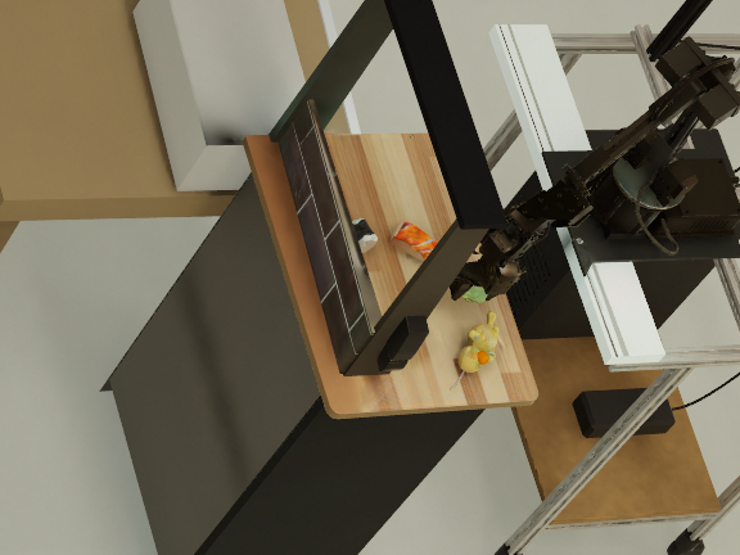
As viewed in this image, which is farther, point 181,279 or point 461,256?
point 181,279

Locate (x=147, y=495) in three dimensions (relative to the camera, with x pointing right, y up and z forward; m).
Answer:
(-0.296, -0.289, 4.832)

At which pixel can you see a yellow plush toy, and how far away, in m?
(478,337), 4.409 m

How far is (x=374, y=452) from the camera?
14.929 ft

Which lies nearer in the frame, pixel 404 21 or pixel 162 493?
pixel 404 21

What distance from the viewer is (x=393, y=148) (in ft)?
14.960

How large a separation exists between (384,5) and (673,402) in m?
1.080

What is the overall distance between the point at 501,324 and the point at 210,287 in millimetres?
405

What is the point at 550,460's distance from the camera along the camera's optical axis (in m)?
4.984

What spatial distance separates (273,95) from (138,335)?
1.519 feet

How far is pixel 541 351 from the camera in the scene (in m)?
5.080

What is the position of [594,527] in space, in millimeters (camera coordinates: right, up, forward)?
(308, -343, 4990)

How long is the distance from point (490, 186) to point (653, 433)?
1.046 metres

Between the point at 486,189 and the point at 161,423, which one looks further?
the point at 161,423

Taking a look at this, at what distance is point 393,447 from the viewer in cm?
455.3

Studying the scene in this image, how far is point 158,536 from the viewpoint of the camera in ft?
15.763

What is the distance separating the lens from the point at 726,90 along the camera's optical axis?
4288 millimetres

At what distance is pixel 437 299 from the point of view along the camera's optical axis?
4232 millimetres
